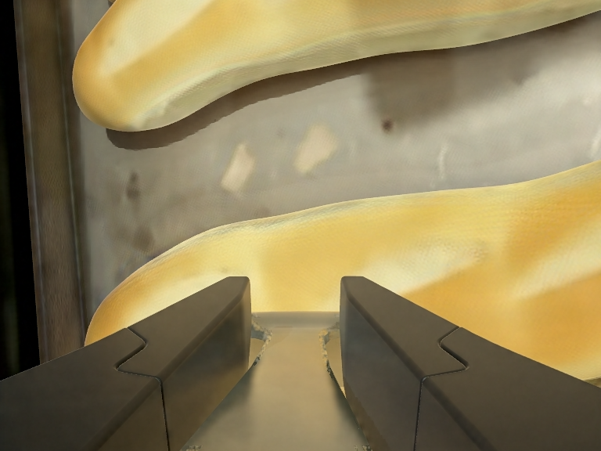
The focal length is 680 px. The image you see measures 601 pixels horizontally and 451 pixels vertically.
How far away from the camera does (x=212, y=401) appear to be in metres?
0.088

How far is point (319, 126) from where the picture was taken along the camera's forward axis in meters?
0.346

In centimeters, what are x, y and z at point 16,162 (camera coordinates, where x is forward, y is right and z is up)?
(44.8, -18.8, 4.2)

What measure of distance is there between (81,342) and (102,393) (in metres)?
0.372

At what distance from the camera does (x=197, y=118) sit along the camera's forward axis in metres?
0.383

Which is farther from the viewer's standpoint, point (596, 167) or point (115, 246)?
point (115, 246)

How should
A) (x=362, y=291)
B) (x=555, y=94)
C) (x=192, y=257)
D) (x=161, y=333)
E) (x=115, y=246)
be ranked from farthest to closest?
(x=115, y=246)
(x=192, y=257)
(x=555, y=94)
(x=362, y=291)
(x=161, y=333)

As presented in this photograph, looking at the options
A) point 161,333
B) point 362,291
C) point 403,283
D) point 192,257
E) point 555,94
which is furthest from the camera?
point 192,257

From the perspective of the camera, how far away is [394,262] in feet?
0.880

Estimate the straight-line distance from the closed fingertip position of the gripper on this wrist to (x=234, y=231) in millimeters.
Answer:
197

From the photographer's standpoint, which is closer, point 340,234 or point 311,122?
point 340,234

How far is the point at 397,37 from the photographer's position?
0.302 metres

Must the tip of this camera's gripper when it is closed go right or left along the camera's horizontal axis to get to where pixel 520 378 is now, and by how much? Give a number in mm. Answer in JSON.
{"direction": "right", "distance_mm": 21}

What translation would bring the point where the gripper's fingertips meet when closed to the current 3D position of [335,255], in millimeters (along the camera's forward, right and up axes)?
(157, 14, 0)

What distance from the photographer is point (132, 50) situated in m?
0.336

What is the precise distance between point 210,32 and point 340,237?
119 millimetres

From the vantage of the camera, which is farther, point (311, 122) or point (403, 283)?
point (311, 122)

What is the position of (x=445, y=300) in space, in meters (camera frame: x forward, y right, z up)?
(0.254, 0.054, -0.028)

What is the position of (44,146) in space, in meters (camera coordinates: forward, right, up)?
(0.418, -0.158, 0.049)

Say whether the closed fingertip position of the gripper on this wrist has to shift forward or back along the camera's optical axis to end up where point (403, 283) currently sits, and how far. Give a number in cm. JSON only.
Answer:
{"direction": "forward", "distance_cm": 14.4}

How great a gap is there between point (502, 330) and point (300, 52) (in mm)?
160

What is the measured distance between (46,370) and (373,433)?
0.044 metres

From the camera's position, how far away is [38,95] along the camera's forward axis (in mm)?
422

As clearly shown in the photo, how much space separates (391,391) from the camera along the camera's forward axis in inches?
3.11

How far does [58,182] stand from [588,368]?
1.057 ft

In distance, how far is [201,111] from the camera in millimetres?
382

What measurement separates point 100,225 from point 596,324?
29.3 centimetres
